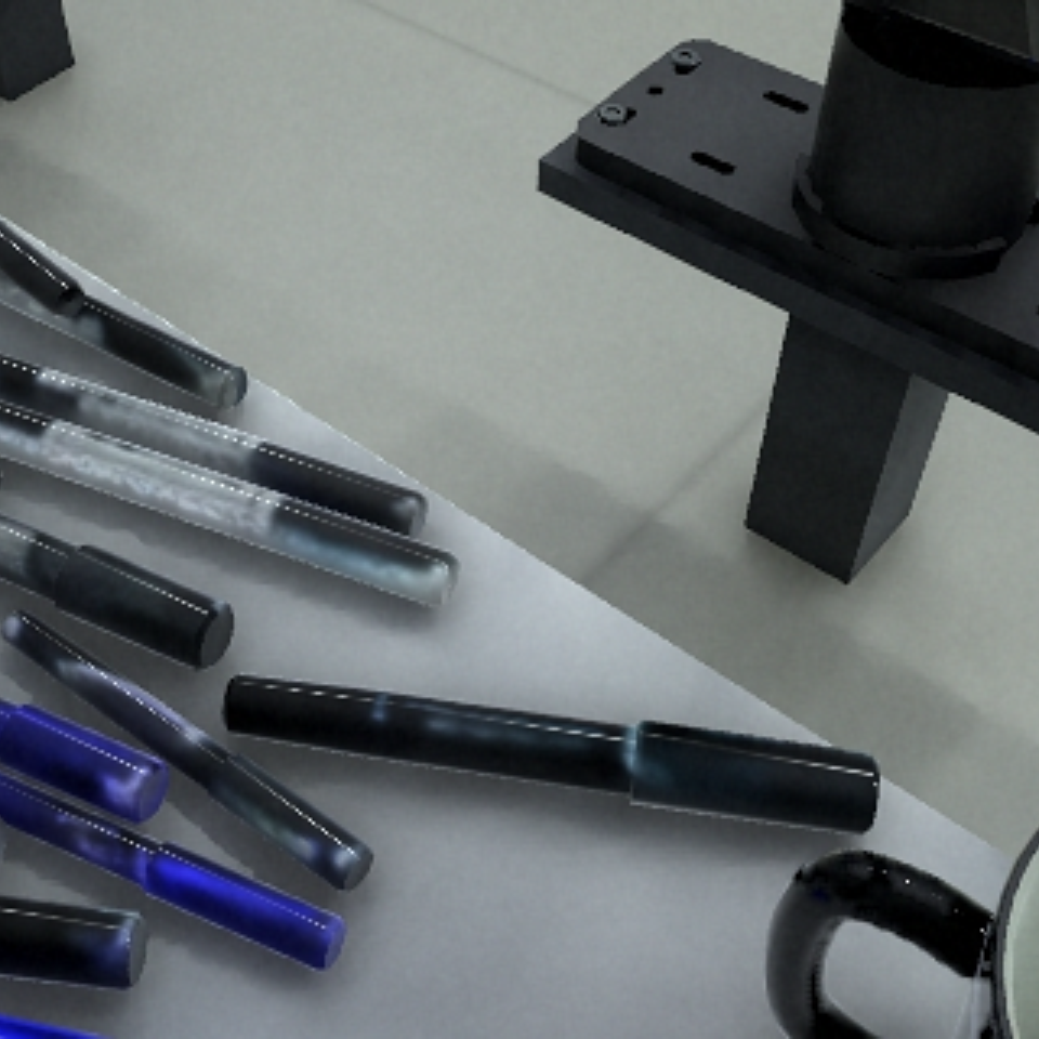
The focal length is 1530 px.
> What's the range from the camera to the pen near 699,764?
31.5 cm
> Give an estimate of the overall length of the pen near 699,764.
13.8 cm
> Give me the width of the pen near 699,764, please.
1.5 cm
